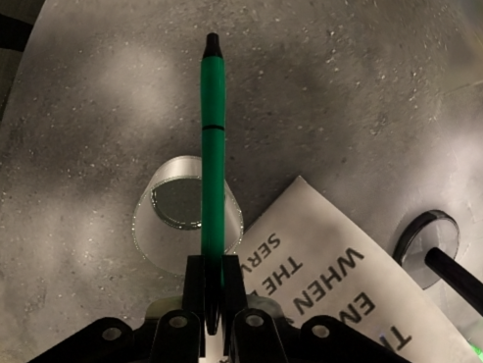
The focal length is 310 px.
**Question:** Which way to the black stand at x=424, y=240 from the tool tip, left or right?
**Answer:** right

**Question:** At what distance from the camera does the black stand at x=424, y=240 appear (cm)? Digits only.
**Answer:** 31.8

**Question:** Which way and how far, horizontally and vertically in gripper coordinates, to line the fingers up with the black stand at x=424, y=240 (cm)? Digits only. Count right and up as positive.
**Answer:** (27.7, -7.6)

